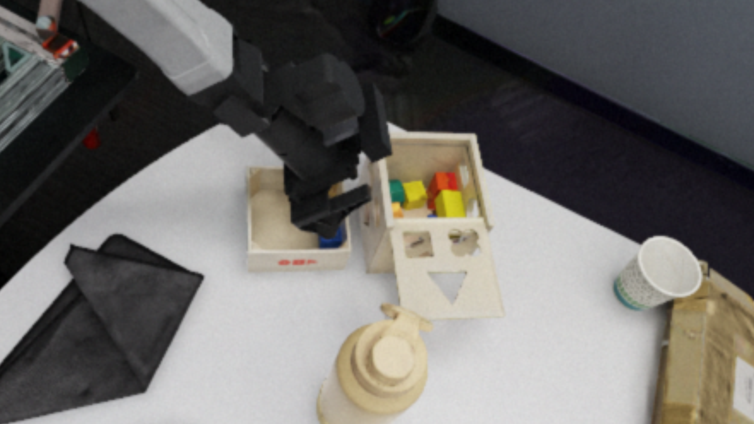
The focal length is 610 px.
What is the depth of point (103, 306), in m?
0.74
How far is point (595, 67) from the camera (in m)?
1.97
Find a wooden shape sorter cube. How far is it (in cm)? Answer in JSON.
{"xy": [450, 149], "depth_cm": 82.6}
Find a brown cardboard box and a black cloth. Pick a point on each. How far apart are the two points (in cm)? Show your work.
Brown cardboard box: pixel (715, 385), depth ≈ 78.9 cm
Black cloth: pixel (58, 373), depth ≈ 70.7 cm
Gap in the image plane ≈ 80.5 cm
Depth gap = 78.9 - 70.7 = 8.2 cm
Total distance = √(gap in the image plane² + depth gap²) = √(80.5² + 8.2²) = 80.9 cm
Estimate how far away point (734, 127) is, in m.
1.93
